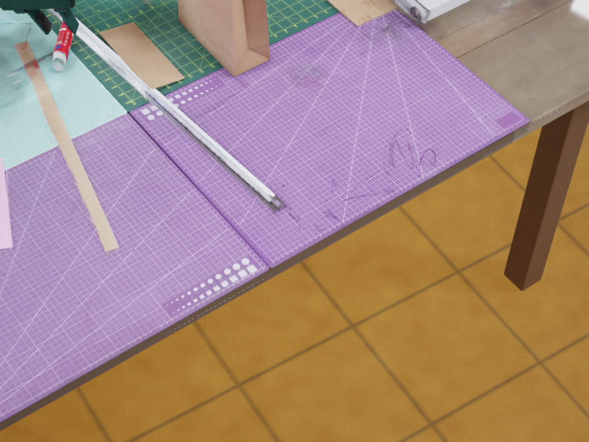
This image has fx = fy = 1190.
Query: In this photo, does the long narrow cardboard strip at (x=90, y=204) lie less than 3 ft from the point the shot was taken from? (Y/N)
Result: N
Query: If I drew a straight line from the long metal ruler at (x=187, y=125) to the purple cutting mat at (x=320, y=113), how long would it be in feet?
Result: Straight line: 0.8 ft.
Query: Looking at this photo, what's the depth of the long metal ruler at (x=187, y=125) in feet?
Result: The long metal ruler at (x=187, y=125) sits about 7.1 ft away.
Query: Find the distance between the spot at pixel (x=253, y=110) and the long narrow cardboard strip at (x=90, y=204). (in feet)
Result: They're about 1.2 ft apart.
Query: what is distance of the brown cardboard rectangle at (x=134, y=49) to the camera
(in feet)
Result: About 7.6 ft from the camera.
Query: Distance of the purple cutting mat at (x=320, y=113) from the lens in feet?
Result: Estimated at 7.3 ft.
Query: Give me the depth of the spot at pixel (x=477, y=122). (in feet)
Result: 7.2 ft.
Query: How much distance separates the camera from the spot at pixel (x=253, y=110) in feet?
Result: That's 7.3 ft.
